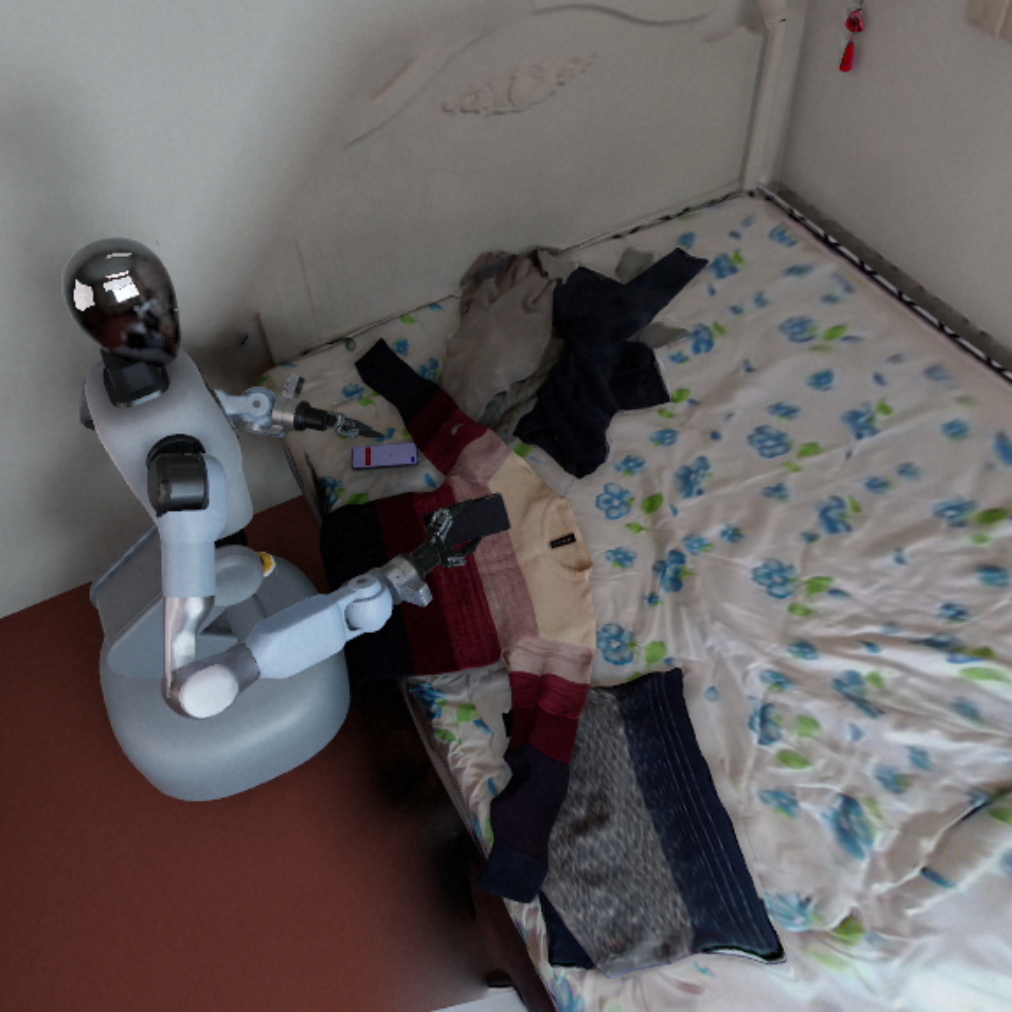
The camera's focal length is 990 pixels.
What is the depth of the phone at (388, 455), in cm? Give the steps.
Actual size ≈ 15.8 cm
Edge pixels: (351, 459), (418, 453)
Apparent size = sqrt((418 - 351)^2 + (459 - 453)^2) = 67 px
Distance = focal length * actual size / apparent size = 990 * 15.8 / 67 = 233.5 cm
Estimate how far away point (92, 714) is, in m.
2.566
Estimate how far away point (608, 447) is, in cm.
224.9
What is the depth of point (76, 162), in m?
2.056
